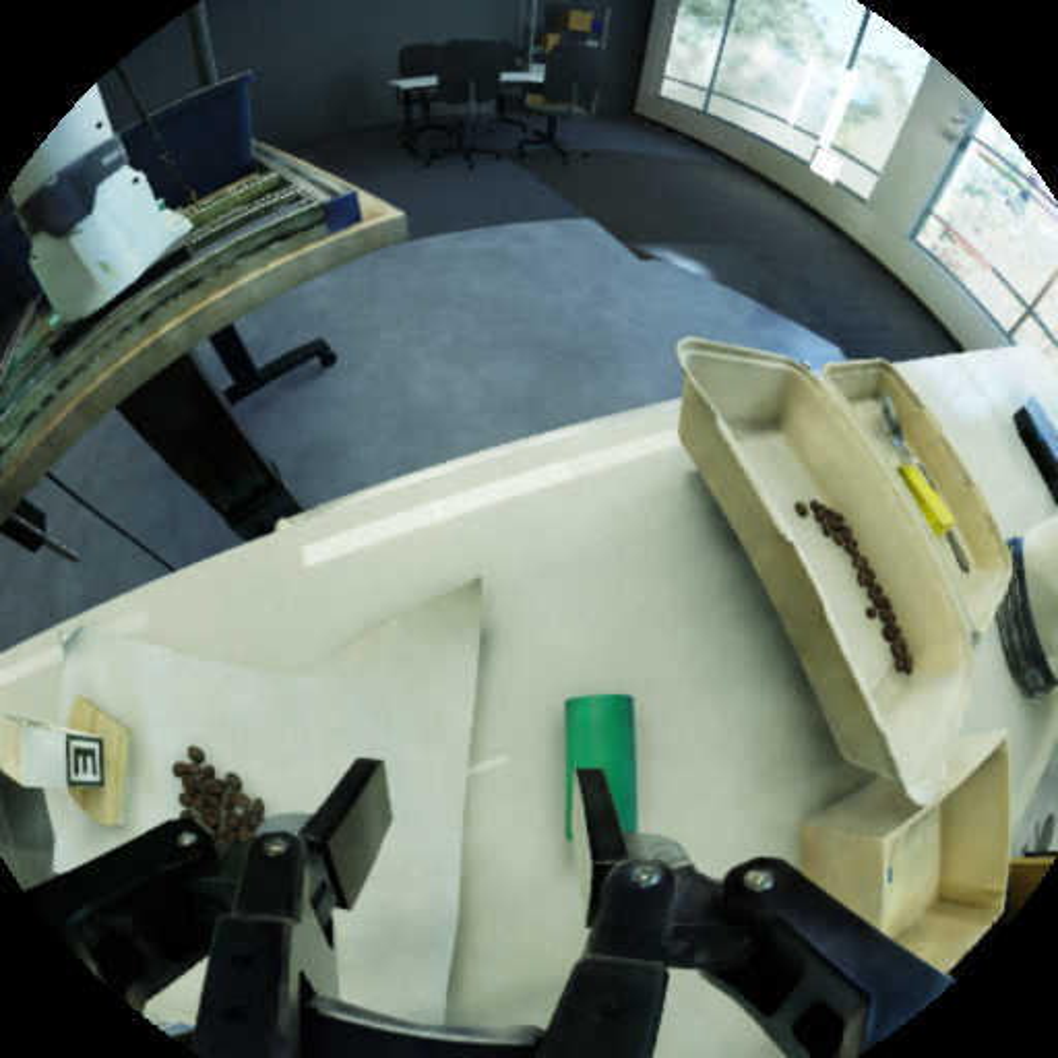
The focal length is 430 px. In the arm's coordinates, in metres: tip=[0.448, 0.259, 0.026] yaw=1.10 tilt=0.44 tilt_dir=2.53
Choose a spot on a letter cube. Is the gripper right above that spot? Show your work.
Letter cube: pixel (96, 749)
Where the gripper would land: (488, 765)
Gap right in the picture ~ -0.218 m
Gap up in the picture ~ -0.032 m (measured in the arm's xy plane; from this camera angle, the point appears above the landing spot)
Picture right, in the arm's axes = (cos(yaw), sin(yaw)) = (cos(1.10), sin(1.10)) = (0.454, 0.891)
Picture up, in the arm's axes = (-sin(yaw), cos(yaw)) = (-0.891, 0.454)
Move = gap right * picture right + gap up * picture up = -0.218 * (0.454, 0.891) + (-0.032) * (-0.891, 0.454) = (-0.070, -0.209) m
New position = tip + move = (0.448, 0.259) + (-0.070, -0.209) = (0.378, 0.050) m
Length of the move = sqrt((-0.070)**2 + (-0.209)**2) = 0.220 m
Lined up (within 0.02 m)? 0.220 >= 0.02, so no
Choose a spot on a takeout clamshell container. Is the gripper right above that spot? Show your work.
Takeout clamshell container: pixel (833, 455)
Where the gripper would land: (488, 765)
Gap right in the picture ~ 0.217 m
Gap up in the picture ~ 0.162 m
Picture right, in the arm's axes = (cos(yaw), sin(yaw)) = (cos(1.10), sin(1.10)) = (0.454, 0.891)
Picture up, in the arm's axes = (-sin(yaw), cos(yaw)) = (-0.891, 0.454)
Move = gap right * picture right + gap up * picture up = 0.217 * (0.454, 0.891) + 0.162 * (-0.891, 0.454) = (-0.046, 0.267) m
New position = tip + move = (0.448, 0.259) + (-0.046, 0.267) = (0.402, 0.526) m
Length of the move = sqrt((-0.046)**2 + 0.267**2) = 0.271 m
Lined up (within 0.02 m)? 0.271 >= 0.02, so no
